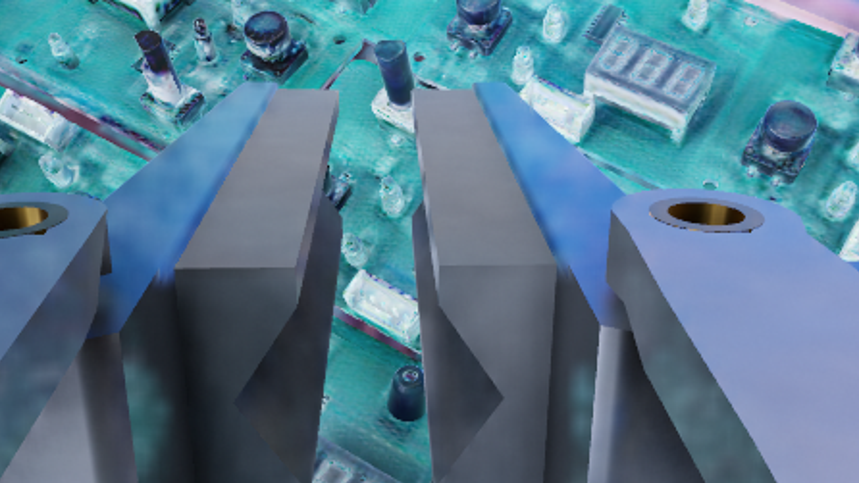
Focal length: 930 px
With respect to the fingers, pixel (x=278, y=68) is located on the left.
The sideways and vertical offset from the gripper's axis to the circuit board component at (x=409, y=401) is 0.004m to the right and 0.050m down.
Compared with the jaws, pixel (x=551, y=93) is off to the right.
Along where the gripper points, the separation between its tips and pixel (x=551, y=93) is 0.081m.
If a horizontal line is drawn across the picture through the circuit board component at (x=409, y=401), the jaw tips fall above it.
